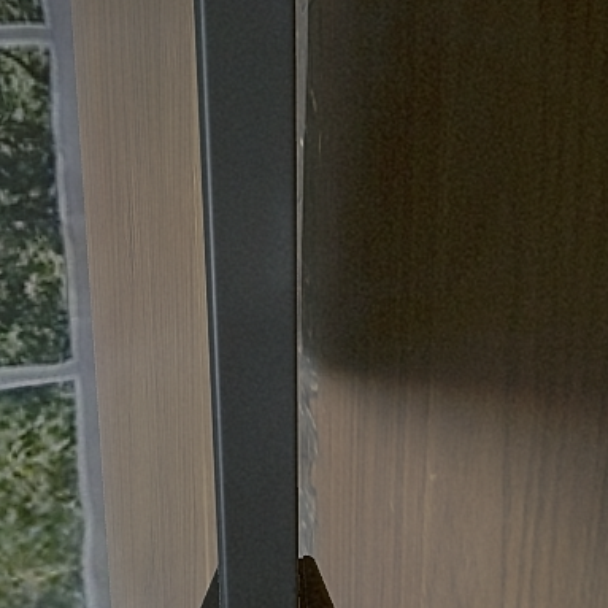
Camera-to-whiteboard seen at (261, 472) range? Use inches.

4.6 inches

How much farther from the camera is the spot at pixel (38, 308) than the spot at pixel (402, 494)? Use inches.

10.8 inches

For this photo, is the spot at pixel (424, 30) or the spot at pixel (38, 499) closer to the camera?

the spot at pixel (424, 30)

Estimate the distance that separates the whiteboard seen at (261, 472) and the spot at pixel (38, 308). Use inches.

19.6 inches

The spot at pixel (499, 275) — depth? Use inches.

10.1 inches

Is the spot at pixel (273, 272) further back in the scene than the spot at pixel (469, 127)? (Y/N)

N

So how far is the spot at pixel (38, 499) from the spot at pixel (499, 275)? Use inches.

17.8 inches

